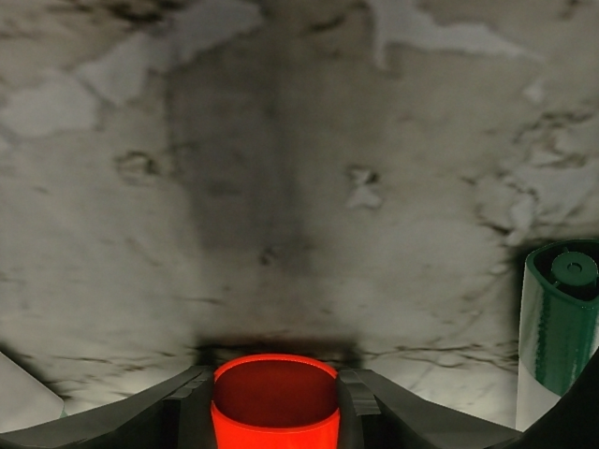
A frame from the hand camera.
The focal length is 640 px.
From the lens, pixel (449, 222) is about 0.094 m away.
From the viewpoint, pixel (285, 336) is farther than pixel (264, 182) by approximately 0.032 m.
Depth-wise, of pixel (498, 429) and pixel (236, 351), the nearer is pixel (498, 429).
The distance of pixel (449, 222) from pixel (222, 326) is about 0.046 m.
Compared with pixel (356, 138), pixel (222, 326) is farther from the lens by 0.035 m.
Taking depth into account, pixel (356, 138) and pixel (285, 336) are 0.050 m apart.
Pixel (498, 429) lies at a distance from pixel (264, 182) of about 0.042 m.
